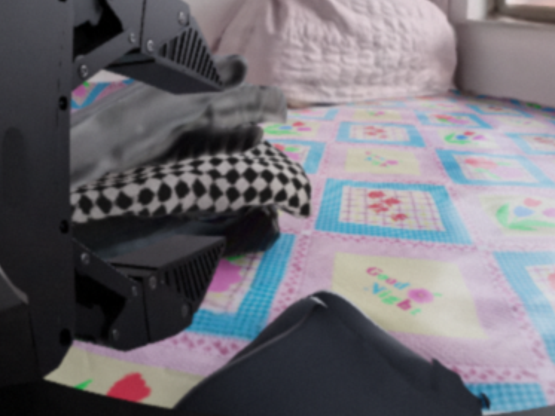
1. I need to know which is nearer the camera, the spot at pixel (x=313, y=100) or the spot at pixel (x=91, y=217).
The spot at pixel (x=91, y=217).
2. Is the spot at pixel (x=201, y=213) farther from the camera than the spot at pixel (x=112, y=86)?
No.
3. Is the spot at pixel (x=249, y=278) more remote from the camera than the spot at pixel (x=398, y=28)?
No.
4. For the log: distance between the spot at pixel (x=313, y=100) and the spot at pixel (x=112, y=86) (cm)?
80.6 cm.
